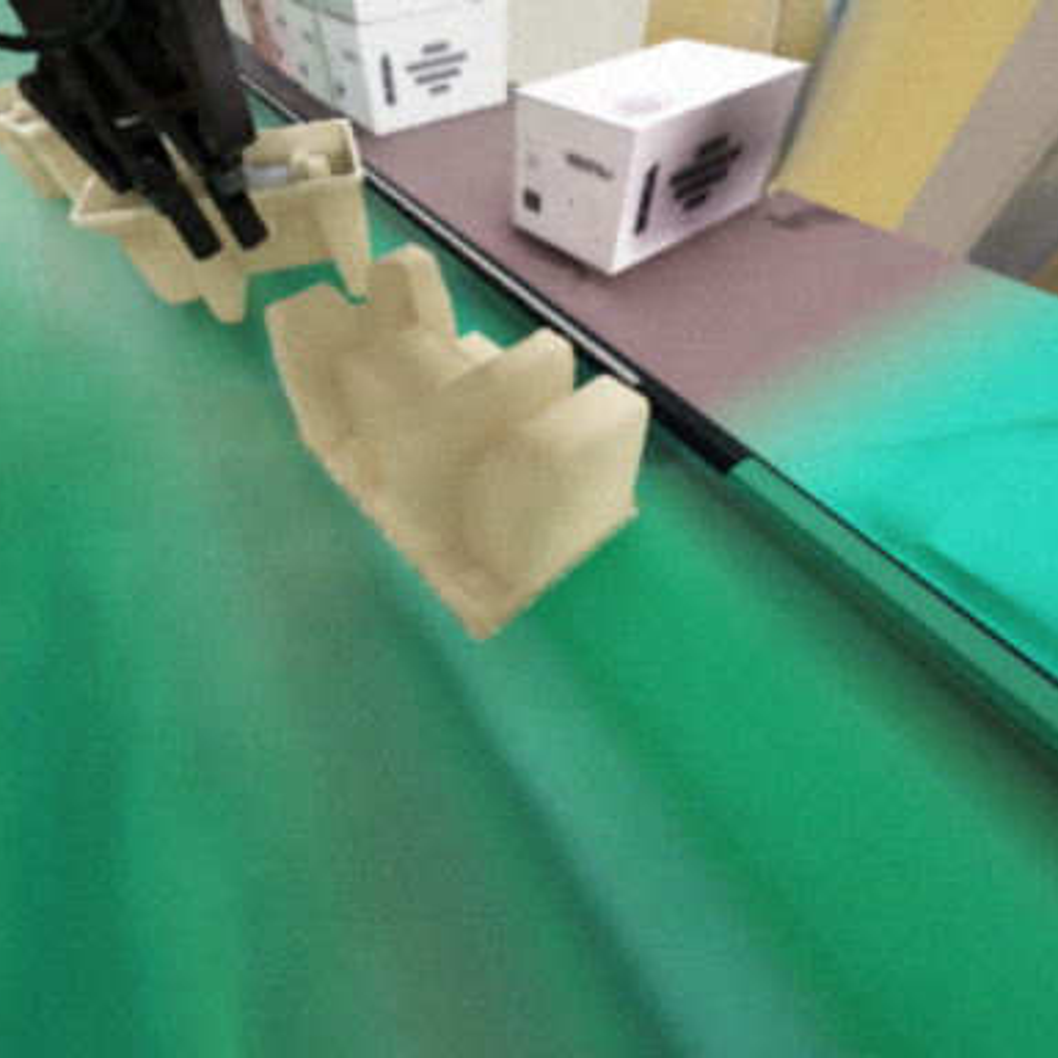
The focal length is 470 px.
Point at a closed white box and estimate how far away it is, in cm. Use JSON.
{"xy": [651, 150], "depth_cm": 37.3}
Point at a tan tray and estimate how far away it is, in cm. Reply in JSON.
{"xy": [511, 513], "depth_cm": 21.9}
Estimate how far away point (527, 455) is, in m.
0.21
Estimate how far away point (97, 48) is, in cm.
22.3
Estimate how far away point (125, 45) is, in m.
0.22
